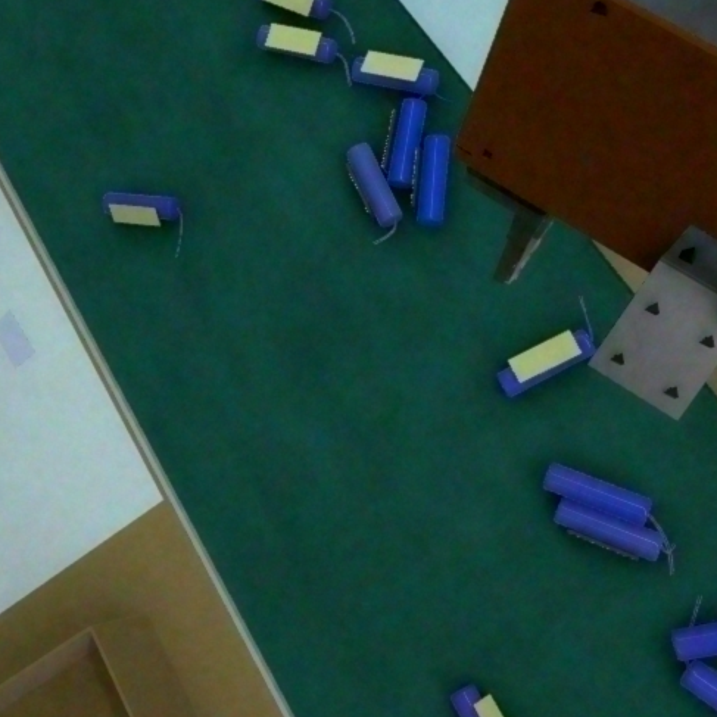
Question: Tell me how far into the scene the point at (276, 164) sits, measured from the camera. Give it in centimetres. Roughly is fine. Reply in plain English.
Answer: About 75 centimetres.

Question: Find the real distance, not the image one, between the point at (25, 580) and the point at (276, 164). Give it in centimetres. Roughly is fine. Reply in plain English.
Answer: I'd say 40 centimetres.

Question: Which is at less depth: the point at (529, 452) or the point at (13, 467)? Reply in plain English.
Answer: Closer: the point at (529, 452)

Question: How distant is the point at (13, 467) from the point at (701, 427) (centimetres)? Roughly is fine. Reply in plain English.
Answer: About 53 centimetres, straight-line.

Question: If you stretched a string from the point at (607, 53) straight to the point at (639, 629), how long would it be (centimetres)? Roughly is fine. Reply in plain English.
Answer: Roughly 50 centimetres in a straight line.

